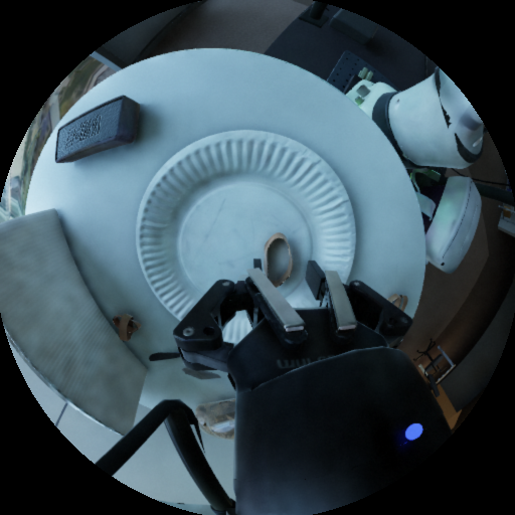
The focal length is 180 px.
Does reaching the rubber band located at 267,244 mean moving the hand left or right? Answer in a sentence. Horizontally, the rubber band located at 267,244 is offset from the gripper to the left.
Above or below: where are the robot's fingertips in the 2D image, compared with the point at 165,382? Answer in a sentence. The robot's fingertips appear above the point at 165,382 in the 2D image.
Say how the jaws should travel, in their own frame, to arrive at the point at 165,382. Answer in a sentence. Relative to the gripper's fingertips, the point at 165,382 is positioned 23.0 cm to the left, 29.7 cm down and 1.8 cm forward.
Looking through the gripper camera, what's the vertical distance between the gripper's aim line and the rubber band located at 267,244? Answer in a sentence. To bring the jaws onto the rubber band located at 267,244 vertically in the wrist view, the gripper should travel 2.2 cm up.
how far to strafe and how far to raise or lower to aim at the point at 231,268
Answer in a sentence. Relative to where the gripper currently aims, the point at 231,268 lies 5.1 cm to the left and 0.5 cm down.
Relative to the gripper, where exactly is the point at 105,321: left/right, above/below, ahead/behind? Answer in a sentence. From the current fingertip position, the point at 105,321 is reached by moving 28.1 cm to the left, 10.6 cm down and 0.9 cm forward.
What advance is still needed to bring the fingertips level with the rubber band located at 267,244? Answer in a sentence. The along-axis distance from the fingertips to the rubber band located at 267,244 works out to 0.5 cm.
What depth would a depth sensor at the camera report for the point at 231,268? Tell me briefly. The camera depth at the point at 231,268 is 18.5 cm.
